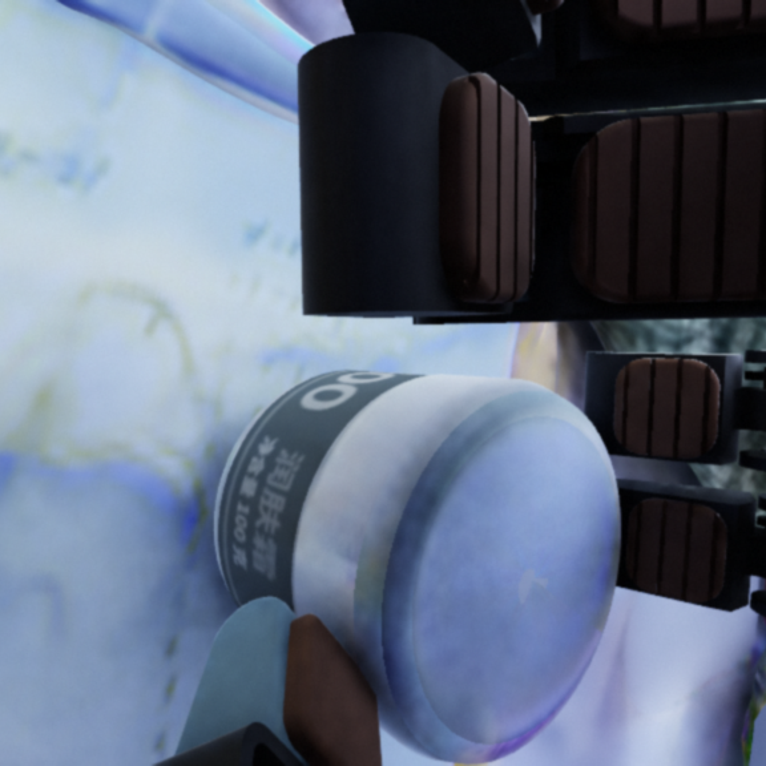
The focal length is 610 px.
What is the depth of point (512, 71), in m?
0.062
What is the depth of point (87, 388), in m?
0.124
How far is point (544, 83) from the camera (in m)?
0.062
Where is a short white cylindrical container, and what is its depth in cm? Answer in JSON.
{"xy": [273, 510], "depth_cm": 10.6}
